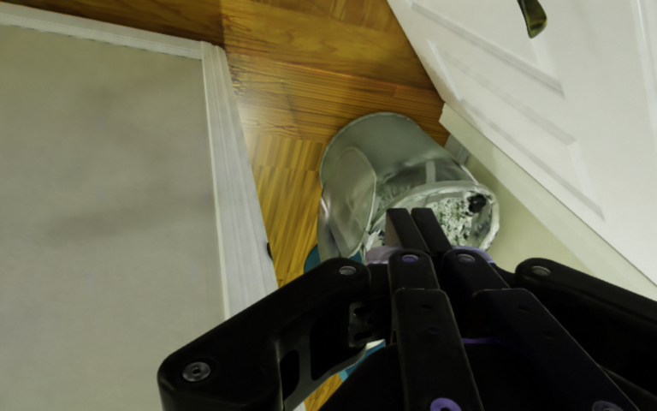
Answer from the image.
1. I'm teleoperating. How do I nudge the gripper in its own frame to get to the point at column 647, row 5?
The fingertips need to go 27.8 cm right, 8.9 cm up and 30.8 cm forward.
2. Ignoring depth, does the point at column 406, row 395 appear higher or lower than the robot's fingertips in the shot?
In the shot, the point at column 406, row 395 appears lower than the robot's fingertips.
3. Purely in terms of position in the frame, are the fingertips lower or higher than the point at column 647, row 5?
In the frame, the fingertips appear lower than the point at column 647, row 5.
